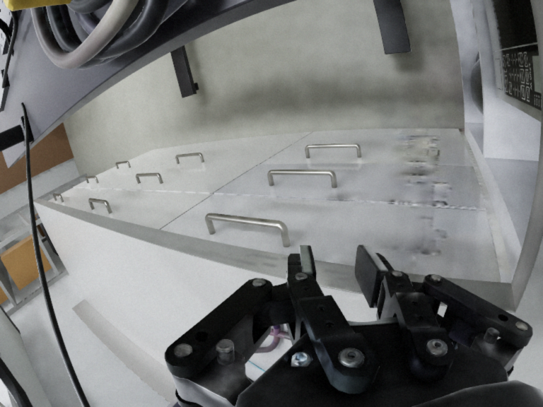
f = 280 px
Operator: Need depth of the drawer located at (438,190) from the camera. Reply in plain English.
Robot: Depth: 415 mm.
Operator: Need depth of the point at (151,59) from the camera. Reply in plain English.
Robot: Depth: 128 mm.
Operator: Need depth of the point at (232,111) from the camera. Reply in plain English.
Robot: Depth: 1331 mm.
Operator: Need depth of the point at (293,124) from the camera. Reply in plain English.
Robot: Depth: 1198 mm.
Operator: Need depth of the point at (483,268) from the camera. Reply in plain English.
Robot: Depth: 238 mm.
